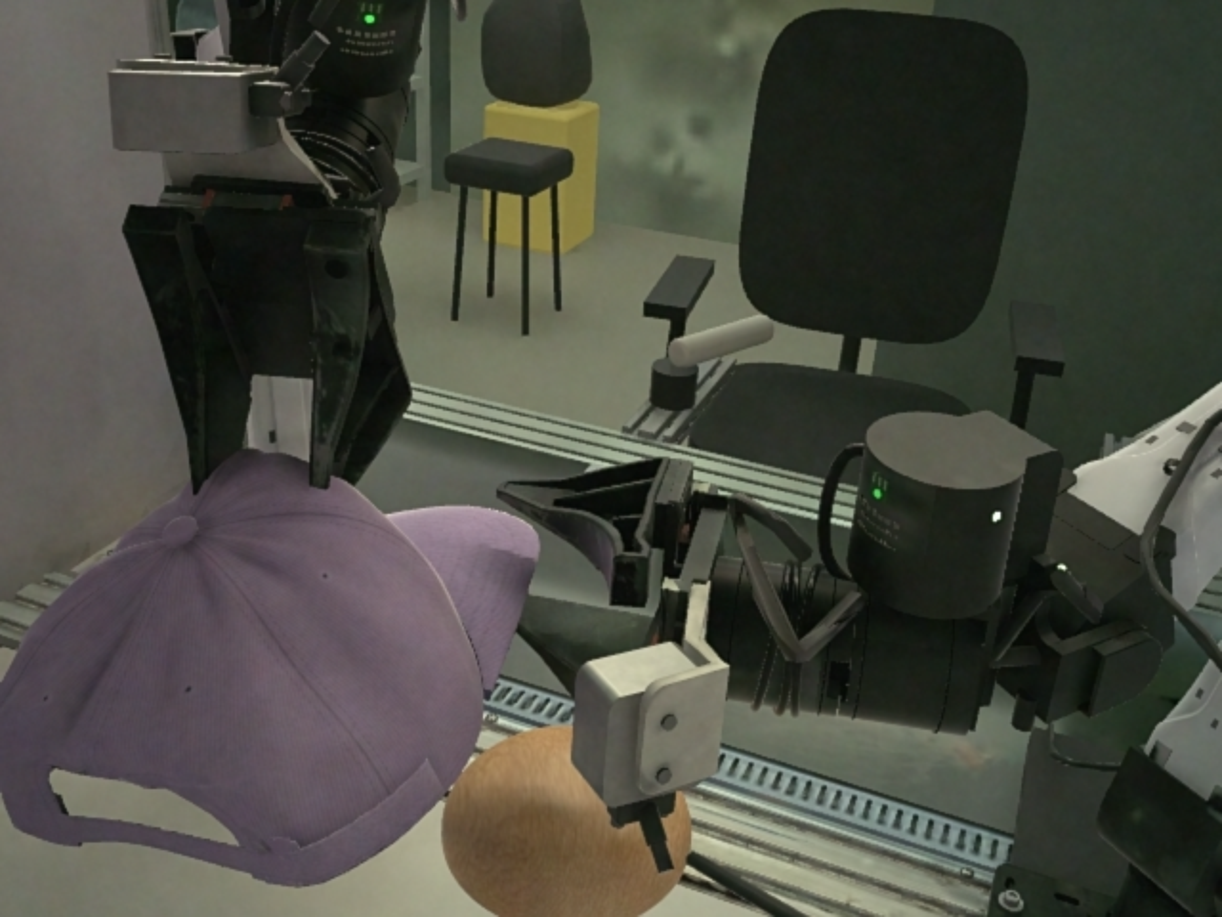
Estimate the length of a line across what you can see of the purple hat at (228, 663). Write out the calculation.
True size ~ 16.7 cm
Edges: (40, 613), (481, 732)
Size in the image = sqrt((481 - 40)**2 + (732 - 613)**2) = 457 px
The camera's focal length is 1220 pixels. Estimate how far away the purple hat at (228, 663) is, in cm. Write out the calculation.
Distance = focal length * true size / size in the image = 1220 * 16.7 / 457 = 44.6 cm
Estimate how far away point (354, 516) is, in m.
0.457
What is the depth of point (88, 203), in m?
1.017
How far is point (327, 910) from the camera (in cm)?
75.9
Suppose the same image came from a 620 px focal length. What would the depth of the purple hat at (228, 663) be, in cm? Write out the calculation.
Distance = focal length * true size / size in the image = 620 * 16.7 / 457 = 22.7 cm
